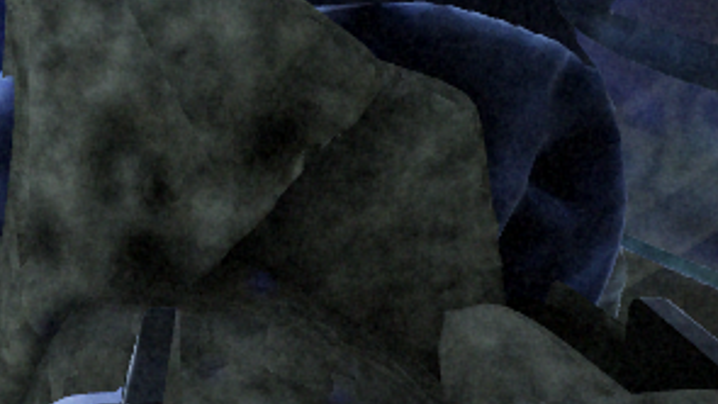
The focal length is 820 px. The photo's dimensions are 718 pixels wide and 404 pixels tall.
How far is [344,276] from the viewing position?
9.28 inches

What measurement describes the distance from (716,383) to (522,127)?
0.392 ft

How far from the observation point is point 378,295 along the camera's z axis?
0.24 metres

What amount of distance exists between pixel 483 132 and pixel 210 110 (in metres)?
0.09

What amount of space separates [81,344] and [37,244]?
0.103 ft

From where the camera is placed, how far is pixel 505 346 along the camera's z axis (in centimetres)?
14.9

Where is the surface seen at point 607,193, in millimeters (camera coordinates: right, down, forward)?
(79, -3, 275)

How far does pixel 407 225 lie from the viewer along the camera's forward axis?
236 millimetres

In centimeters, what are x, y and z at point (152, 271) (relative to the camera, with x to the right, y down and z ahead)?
(-5.1, 1.7, 19.9)

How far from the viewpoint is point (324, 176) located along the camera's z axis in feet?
0.73

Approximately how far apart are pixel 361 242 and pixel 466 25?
0.217 ft

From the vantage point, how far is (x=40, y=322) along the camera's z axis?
0.602 feet

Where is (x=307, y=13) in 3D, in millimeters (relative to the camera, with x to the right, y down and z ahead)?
(-12, -43, 185)

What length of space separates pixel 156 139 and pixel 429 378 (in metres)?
0.10

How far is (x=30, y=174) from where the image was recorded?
0.18 metres

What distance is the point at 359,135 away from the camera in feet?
0.73

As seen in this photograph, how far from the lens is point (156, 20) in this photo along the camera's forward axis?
17.1 centimetres
